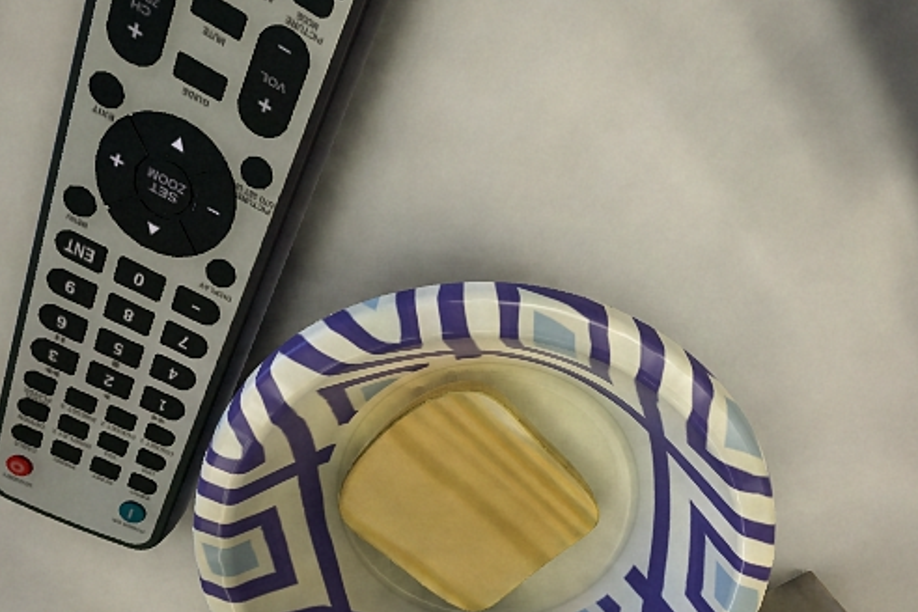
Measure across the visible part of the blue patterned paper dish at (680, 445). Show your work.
Real size ~ 14.3 cm
Opposite edges: (194, 523), (775, 523)
Size in pixels = 775 - 194 = 581 px
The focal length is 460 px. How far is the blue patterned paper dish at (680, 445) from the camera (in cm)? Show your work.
Distance = focal length * real size / size in pixels = 460 * 14.3 / 581 = 11.3 cm
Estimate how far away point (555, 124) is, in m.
0.119
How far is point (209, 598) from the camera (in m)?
0.122
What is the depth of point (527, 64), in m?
0.114
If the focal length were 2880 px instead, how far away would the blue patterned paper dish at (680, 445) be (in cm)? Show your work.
Distance = focal length * real size / size in pixels = 2880 * 14.3 / 581 = 70.9 cm
